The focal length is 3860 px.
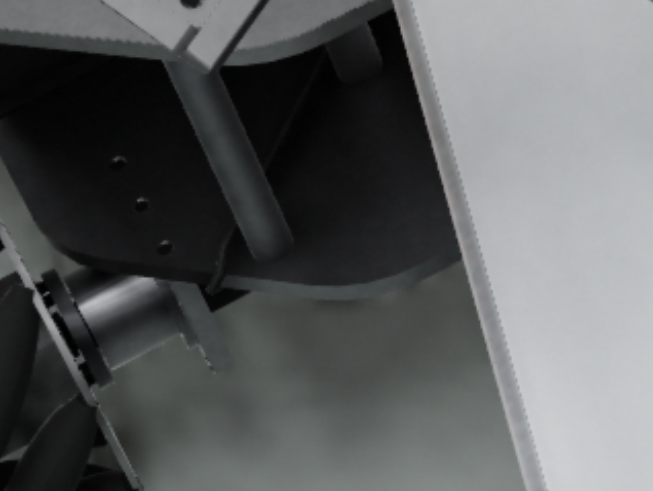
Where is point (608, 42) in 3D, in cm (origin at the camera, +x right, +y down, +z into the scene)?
(6.0, -4.3, 81.3)

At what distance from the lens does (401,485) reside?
6.093ft

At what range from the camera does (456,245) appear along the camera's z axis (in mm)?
1719

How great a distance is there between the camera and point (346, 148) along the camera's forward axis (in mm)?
1777

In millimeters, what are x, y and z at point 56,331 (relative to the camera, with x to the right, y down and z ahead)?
(-121, 39, 1737)

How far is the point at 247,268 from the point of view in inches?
68.75

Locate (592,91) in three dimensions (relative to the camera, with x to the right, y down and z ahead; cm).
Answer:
(5.5, -3.2, 80.5)

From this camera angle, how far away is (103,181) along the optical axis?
1807mm

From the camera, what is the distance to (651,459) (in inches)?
29.06

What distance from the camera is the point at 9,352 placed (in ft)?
5.682

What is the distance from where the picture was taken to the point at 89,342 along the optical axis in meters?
1.796

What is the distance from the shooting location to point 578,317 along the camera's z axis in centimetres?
76.6
